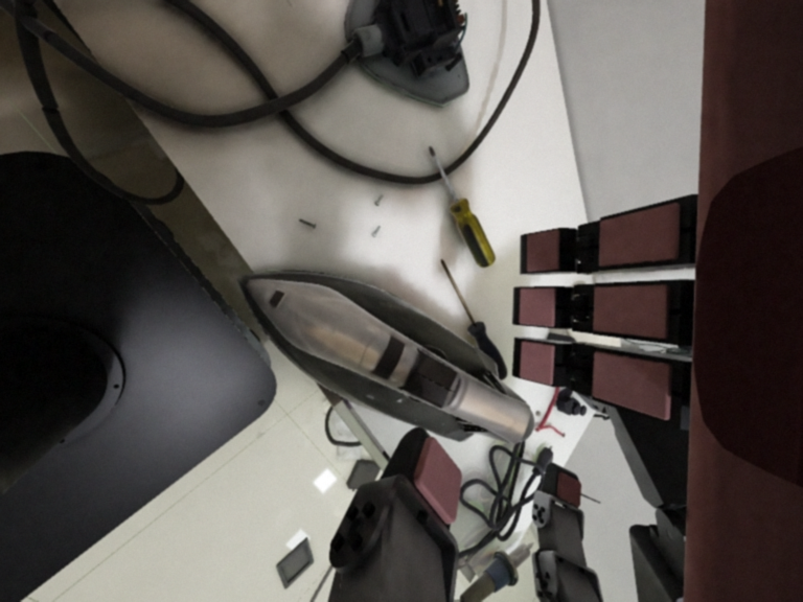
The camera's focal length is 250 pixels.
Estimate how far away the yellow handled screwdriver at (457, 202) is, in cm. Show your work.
True span ≈ 15.0 cm
Opposite edges: (429, 146), (489, 266)
Span in pixels = √((489 − 429)² + (266 − 146)²) = 134 px
Distance = focal length × true span / span in pixels = 250 × 15.0 / 134 = 28.0 cm
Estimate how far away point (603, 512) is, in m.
1.034
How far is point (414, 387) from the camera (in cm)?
14.8
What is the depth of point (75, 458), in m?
0.398
